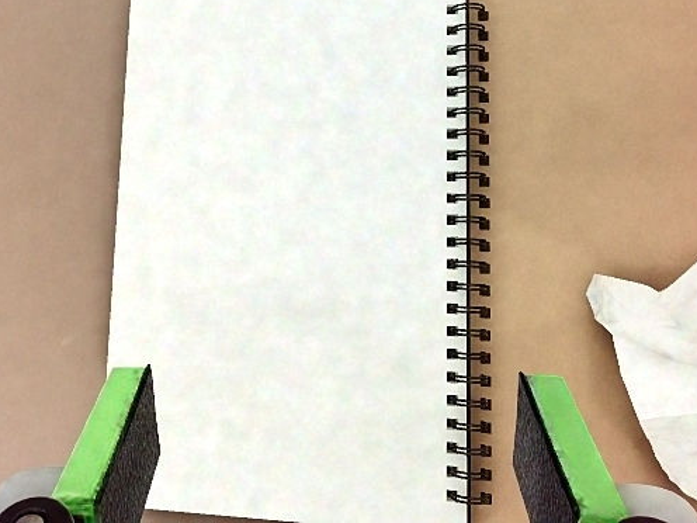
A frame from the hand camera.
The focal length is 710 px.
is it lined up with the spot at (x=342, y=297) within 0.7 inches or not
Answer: nope
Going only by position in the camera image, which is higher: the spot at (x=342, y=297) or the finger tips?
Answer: the spot at (x=342, y=297)
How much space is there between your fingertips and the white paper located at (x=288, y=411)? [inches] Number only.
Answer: 4.8
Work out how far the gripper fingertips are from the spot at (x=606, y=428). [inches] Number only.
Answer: 6.1
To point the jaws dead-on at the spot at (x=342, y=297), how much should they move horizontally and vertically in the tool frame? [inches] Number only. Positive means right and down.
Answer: [0.2, 1.6]
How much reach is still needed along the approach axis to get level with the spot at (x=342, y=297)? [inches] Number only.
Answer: 4.4
